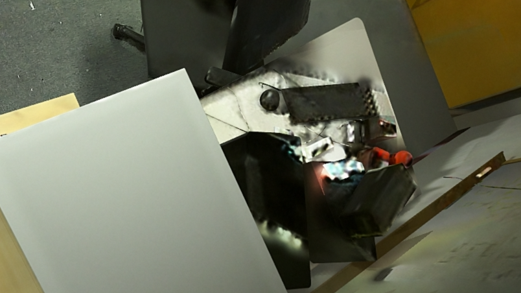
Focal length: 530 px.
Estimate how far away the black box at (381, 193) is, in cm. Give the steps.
Physical size ≈ 28.6 cm
Endpoints: (352, 238), (402, 163)
Size in the image = √((402 − 352)² + (238 − 163)²) = 90 px
Distance from the camera = focal length × physical size / size in the image = 530 × 28.6 / 90 = 168.4 cm
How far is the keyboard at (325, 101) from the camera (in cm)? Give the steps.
Physical size ≈ 14.7 cm
Endpoints: (324, 85), (327, 119)
Size in the image = √((327 − 324)² + (119 − 85)²) = 34 px
Distance from the camera = focal length × physical size / size in the image = 530 × 14.7 / 34 = 229.1 cm
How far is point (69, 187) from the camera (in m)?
0.801
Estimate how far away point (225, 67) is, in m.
2.274
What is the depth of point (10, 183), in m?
0.759
